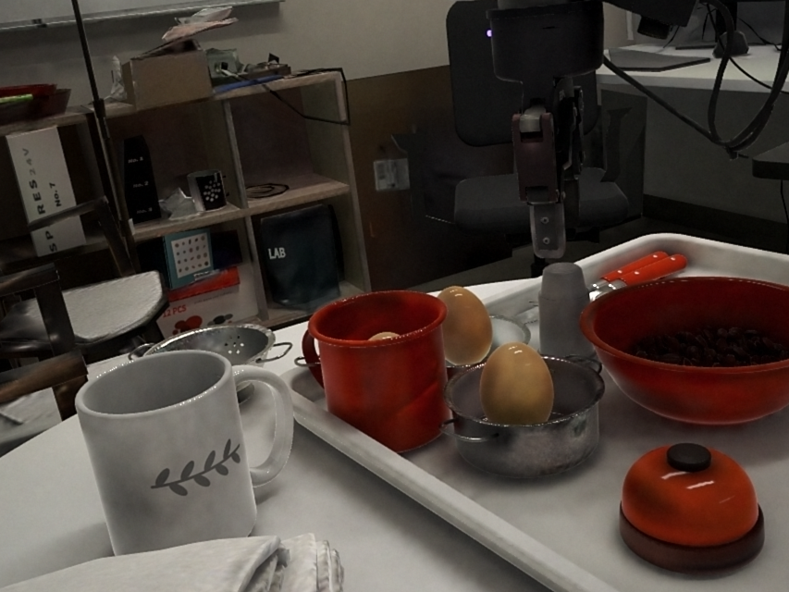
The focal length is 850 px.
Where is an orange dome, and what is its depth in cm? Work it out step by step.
Location: (702, 486)
Opposite edges: (619, 509), (761, 509)
Size in pixels = 761 - 619 = 142 px
Real size ≈ 6.7 cm
Distance = focal length · real size / size in pixels = 850 · 6.7 / 142 = 40.1 cm
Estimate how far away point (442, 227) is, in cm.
237.5
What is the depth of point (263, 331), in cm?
67.3
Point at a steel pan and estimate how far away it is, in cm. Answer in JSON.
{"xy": [579, 388], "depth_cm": 54.7}
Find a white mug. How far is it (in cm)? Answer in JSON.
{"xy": [158, 445], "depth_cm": 42.7}
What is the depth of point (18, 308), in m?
1.83
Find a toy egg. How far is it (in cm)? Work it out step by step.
Location: (508, 393)
Opposite edges: (480, 382), (553, 382)
Size in pixels = 553 - 480 = 73 px
Real size ≈ 4.4 cm
Distance = focal length · real size / size in pixels = 850 · 4.4 / 73 = 51.2 cm
